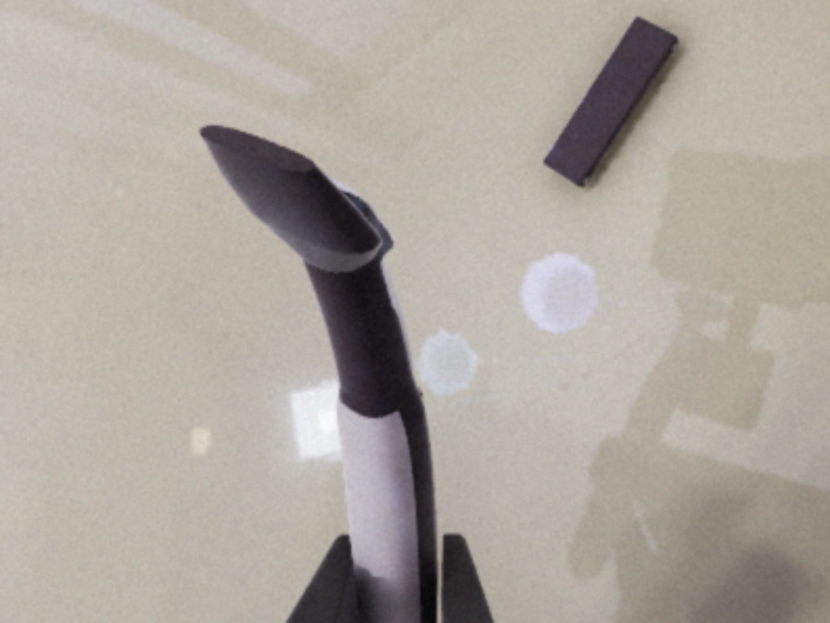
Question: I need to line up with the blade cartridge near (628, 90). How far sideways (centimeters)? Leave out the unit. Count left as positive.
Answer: -4.8

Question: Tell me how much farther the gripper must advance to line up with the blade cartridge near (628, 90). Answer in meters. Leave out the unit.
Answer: 0.089

